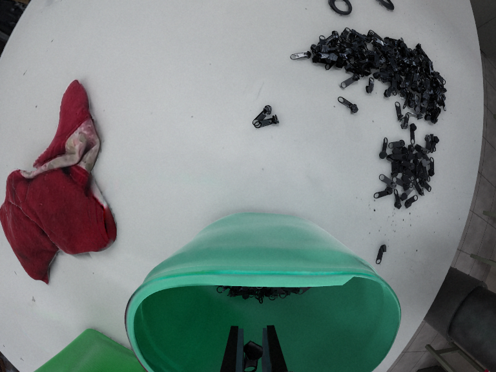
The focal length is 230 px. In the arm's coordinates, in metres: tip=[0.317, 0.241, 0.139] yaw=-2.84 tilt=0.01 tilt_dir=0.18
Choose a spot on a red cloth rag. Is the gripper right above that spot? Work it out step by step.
Red cloth rag: at (72, 219)
Going straight down, the gripper lands at: (251, 257)
Offset right in the image: about -0.260 m
Offset up in the image: about 0.040 m
Image right, in the arm's axes = (cos(yaw), sin(yaw)) = (cos(-2.84), sin(-2.84)) = (-0.955, -0.297)
Image up, in the arm's axes = (-sin(yaw), cos(yaw)) = (0.297, -0.955)
Move = offset right * image right + offset up * image up = -0.260 * (-0.955, -0.297) + 0.040 * (0.297, -0.955) = (0.260, 0.039) m
New position = tip + move = (0.317, 0.241) + (0.260, 0.039) = (0.577, 0.280) m
Length of the move = sqrt(0.260^2 + 0.039^2) = 0.263 m
Lined up (within 0.02 m)? 0.263 >= 0.02, so no
